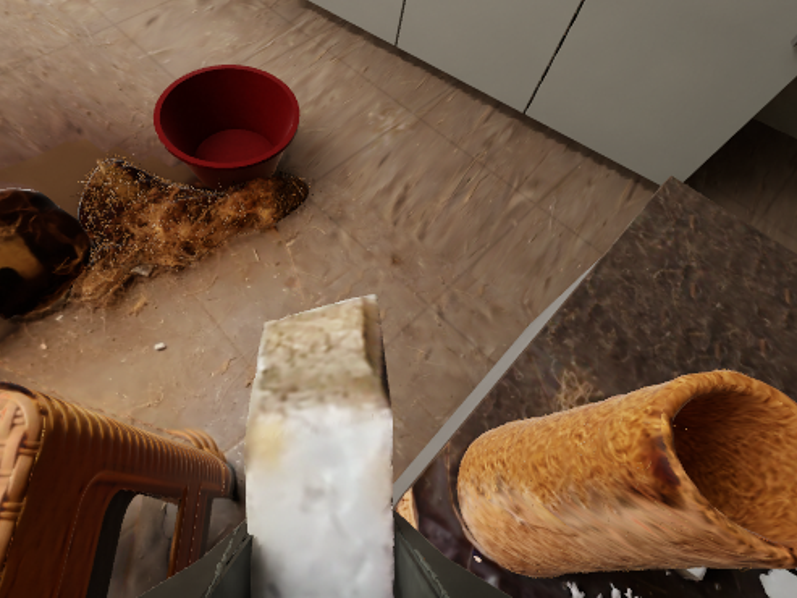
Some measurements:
(1) Is the target, the brown hollow cylinder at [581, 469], left or right of where the fingers are?
Solution: Right
(2) From the camera, how far is the brown hollow cylinder (millimetres)?
Solution: 253mm
